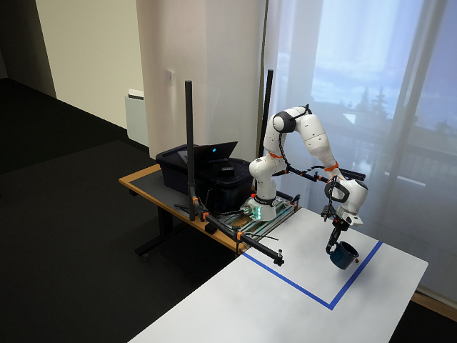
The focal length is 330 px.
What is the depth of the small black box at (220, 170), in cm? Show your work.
Actual span ≈ 14.1 cm
Edge pixels: (213, 170), (234, 170)
Span in pixels = 234 − 213 = 21 px
Depth = focal length × actual span / span in pixels = 330 × 14.1 / 21 = 221.6 cm
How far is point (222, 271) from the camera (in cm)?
164.0
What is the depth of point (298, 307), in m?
1.454
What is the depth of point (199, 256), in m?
2.469
